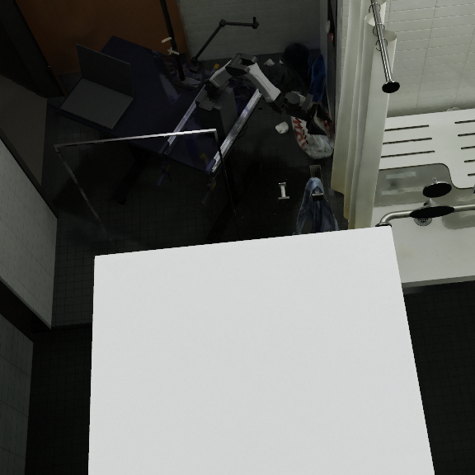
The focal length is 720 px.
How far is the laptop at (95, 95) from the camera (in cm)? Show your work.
Physical size ≈ 35.5 cm
Edges: (86, 120), (110, 56)
Size in pixels = √((110 - 86)² + (120 - 56)²) = 68 px
Distance = focal length · physical size / size in pixels = 720 · 35.5 / 68 = 375.9 cm
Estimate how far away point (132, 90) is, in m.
3.825
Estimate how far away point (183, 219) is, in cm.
461.2
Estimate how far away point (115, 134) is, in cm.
378.2
